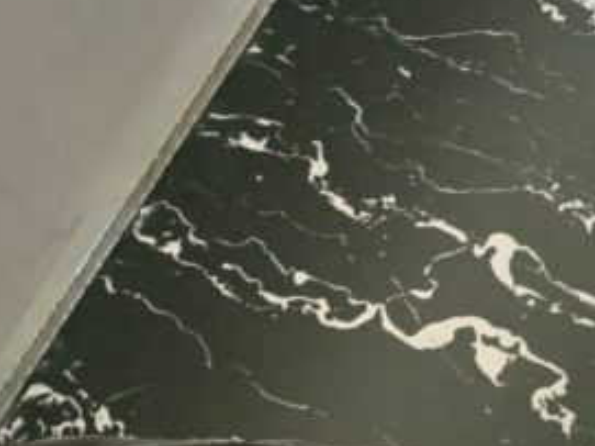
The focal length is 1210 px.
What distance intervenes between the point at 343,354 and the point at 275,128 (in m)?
0.13

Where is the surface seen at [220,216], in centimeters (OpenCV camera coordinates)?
(-3.7, -0.3, 57.9)

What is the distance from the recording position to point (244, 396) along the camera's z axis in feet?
1.75

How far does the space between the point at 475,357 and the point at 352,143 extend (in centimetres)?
12.4

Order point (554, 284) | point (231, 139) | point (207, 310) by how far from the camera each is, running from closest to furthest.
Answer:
point (554, 284) → point (207, 310) → point (231, 139)

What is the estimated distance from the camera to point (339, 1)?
0.61 meters

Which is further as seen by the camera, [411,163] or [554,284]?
[411,163]

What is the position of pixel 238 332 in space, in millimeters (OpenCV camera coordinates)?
(-27, 50, 548)

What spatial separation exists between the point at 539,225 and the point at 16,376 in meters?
0.26

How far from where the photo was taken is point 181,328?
0.56 m

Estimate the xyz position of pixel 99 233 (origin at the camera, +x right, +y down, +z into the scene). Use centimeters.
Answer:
(-9.9, 0.6, 60.4)

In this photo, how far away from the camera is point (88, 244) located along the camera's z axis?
60.3cm

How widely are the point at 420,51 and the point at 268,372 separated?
0.17 meters

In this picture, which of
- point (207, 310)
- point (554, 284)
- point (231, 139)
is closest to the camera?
point (554, 284)

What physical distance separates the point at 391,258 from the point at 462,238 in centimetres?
3.2

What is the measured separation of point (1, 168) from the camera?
0.55m

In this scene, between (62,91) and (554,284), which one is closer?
(554,284)

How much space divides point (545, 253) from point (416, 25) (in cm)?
14.0

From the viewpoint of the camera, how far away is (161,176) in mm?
599

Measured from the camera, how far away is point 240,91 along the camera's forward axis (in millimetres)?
608

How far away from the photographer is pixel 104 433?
0.55m

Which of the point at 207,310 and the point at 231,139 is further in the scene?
the point at 231,139

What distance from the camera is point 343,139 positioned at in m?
0.58
